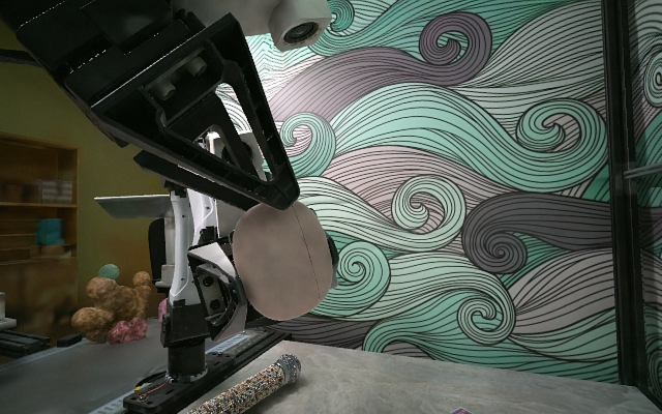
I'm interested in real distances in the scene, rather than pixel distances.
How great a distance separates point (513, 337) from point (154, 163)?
0.751 metres

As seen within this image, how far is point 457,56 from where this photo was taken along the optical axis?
2.401ft

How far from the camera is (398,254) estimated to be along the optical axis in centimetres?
76.6

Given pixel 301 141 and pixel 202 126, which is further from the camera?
pixel 301 141

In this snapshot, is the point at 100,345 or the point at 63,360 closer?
the point at 63,360

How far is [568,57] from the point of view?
65.4cm

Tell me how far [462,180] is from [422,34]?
1.191 feet

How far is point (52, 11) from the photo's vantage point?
100 millimetres

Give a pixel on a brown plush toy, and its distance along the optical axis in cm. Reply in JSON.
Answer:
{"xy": [111, 297], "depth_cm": 83.1}

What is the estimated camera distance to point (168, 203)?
1149 millimetres

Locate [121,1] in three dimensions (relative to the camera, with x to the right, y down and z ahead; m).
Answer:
(-0.071, -0.069, 0.108)

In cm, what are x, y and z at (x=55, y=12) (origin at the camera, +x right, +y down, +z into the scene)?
(-8.7, -6.1, 10.1)

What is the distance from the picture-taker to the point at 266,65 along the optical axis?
3.021 ft

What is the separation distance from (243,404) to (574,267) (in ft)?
2.169

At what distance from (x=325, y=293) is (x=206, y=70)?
12.3 centimetres

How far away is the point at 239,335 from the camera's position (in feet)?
2.746

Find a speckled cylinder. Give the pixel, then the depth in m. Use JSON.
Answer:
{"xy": [247, 388], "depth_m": 0.499}

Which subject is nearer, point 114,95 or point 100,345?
point 114,95

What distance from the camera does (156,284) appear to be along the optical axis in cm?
143.3
